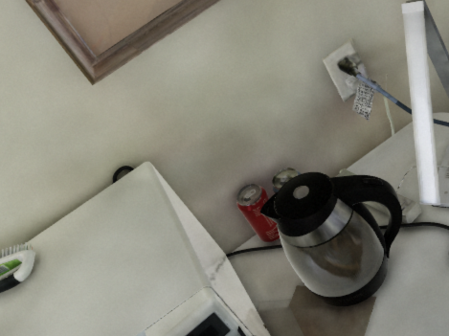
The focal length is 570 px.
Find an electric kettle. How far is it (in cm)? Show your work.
Location: (320, 247)
Edges: (311, 172), (377, 286)
Size in pixels = sqrt((377 - 311)^2 + (286 - 172)^2) = 132 px
Real size ≈ 22.9 cm
Distance from the camera = focal length * real size / size in pixels = 570 * 22.9 / 132 = 98.9 cm
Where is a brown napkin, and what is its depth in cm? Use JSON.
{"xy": [321, 321], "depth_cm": 99.9}
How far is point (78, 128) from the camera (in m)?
0.978
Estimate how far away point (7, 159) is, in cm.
95.1
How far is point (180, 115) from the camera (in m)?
1.047
